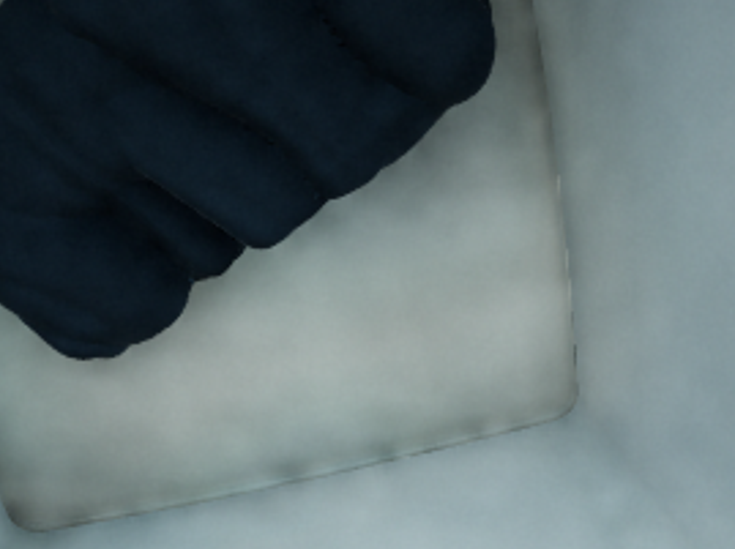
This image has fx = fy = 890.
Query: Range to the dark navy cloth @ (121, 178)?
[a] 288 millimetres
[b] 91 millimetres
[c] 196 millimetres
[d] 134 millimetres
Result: a
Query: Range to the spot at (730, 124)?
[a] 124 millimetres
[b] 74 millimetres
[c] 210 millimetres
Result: c
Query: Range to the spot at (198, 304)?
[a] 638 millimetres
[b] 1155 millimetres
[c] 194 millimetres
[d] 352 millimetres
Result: d
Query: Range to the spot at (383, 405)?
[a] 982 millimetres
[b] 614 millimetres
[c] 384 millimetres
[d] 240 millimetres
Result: c
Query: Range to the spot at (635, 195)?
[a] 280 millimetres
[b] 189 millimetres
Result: a
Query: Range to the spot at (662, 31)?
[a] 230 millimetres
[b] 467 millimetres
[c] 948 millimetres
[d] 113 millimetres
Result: a
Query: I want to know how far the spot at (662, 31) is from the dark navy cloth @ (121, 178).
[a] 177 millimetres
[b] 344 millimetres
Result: a
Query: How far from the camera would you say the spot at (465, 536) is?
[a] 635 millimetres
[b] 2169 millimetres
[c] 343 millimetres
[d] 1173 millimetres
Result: c
